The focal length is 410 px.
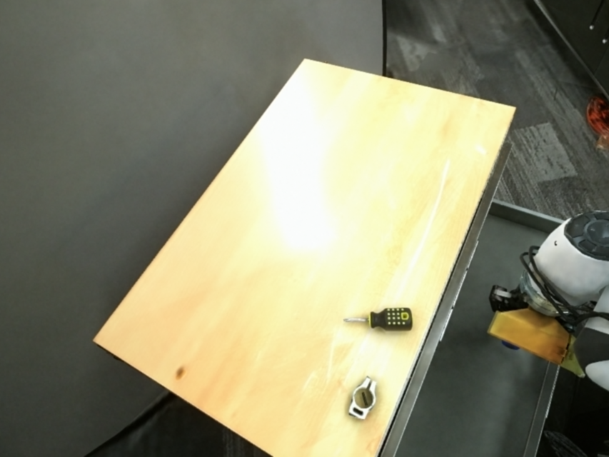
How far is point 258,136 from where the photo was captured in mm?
832

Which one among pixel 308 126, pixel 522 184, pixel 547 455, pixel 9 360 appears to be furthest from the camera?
pixel 522 184

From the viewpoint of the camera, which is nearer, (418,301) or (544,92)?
(418,301)

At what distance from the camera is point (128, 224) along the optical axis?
1.030 meters

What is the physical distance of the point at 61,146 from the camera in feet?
2.722

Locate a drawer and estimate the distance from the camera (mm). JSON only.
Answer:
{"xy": [449, 292], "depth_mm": 670}

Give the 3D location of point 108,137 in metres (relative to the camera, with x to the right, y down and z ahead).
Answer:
(-0.421, -0.195, 0.896)

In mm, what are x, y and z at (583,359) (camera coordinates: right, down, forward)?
(322, 151, 471)

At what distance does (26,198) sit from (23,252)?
4.78 inches

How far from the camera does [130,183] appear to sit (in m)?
0.983

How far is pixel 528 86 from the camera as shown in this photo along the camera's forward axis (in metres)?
1.915

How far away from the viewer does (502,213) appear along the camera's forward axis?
943 millimetres

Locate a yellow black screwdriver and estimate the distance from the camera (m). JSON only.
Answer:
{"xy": [398, 319], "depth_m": 0.571}

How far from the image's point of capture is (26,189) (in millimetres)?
811

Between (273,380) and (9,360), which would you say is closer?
(273,380)

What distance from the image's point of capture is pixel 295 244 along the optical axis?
2.273ft

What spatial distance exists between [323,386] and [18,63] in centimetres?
73.5

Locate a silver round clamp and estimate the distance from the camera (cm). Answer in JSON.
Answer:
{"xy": [358, 415], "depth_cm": 53.1}

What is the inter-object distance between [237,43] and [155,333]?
2.457 feet

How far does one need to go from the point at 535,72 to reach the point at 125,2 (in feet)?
6.116
